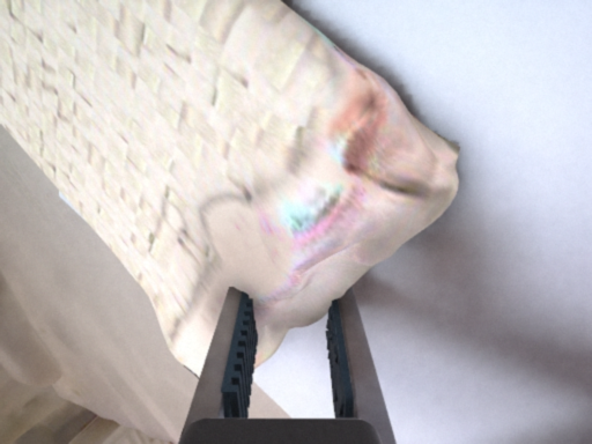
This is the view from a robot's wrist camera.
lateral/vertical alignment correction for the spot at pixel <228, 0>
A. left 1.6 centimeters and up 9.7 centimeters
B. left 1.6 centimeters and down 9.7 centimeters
A. left 1.6 centimeters and up 9.7 centimeters
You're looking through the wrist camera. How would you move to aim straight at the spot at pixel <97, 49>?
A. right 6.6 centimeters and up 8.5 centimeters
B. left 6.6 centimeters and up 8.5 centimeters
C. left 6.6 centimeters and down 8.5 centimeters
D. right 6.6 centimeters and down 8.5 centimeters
B. left 6.6 centimeters and up 8.5 centimeters
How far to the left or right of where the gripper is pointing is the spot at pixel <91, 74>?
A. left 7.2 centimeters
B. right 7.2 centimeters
A. left 7.2 centimeters
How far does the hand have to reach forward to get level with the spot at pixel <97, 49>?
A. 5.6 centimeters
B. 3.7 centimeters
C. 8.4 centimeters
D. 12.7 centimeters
B. 3.7 centimeters
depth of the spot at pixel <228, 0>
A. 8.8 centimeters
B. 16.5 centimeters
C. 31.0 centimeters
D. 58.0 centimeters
A. 8.8 centimeters
